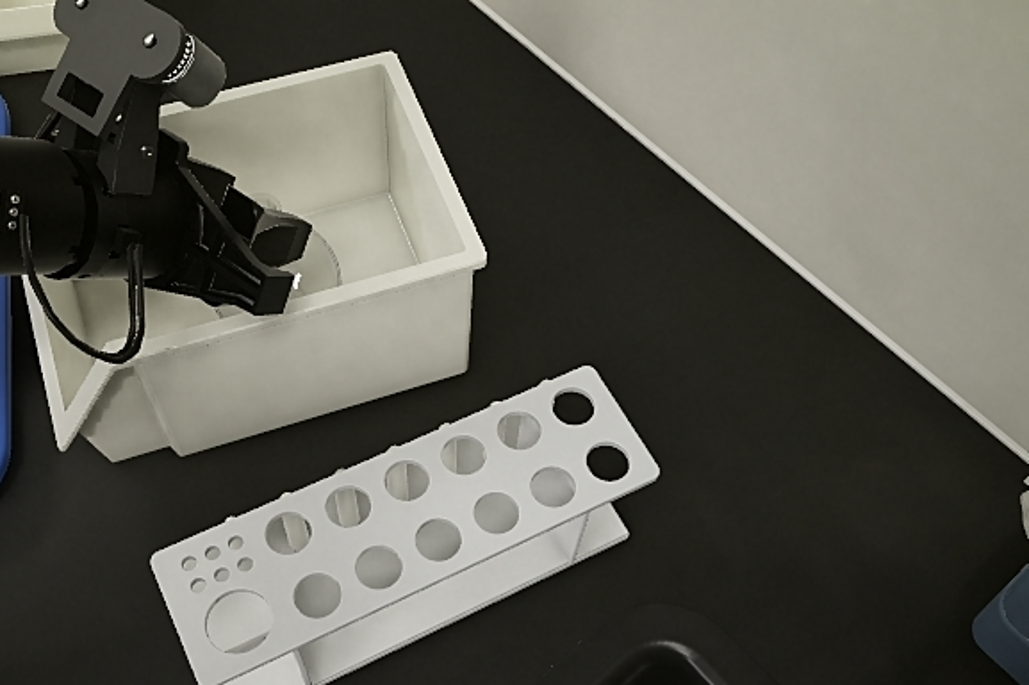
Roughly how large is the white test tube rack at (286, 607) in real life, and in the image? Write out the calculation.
Actual span: about 23.7 cm
Edges: (184, 645), (636, 431)
Apparent span = sqrt((636 - 184)^2 + (645 - 431)^2) = 500 px
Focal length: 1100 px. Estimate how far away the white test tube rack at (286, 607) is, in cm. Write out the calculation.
Depth = focal length * actual span / apparent span = 1100 * 23.7 / 500 = 52.1 cm
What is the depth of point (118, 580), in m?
0.598
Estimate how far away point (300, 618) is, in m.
0.496
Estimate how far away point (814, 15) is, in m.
0.579
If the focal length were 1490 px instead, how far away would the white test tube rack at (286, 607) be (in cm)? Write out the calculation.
Depth = focal length * actual span / apparent span = 1490 * 23.7 / 500 = 70.6 cm
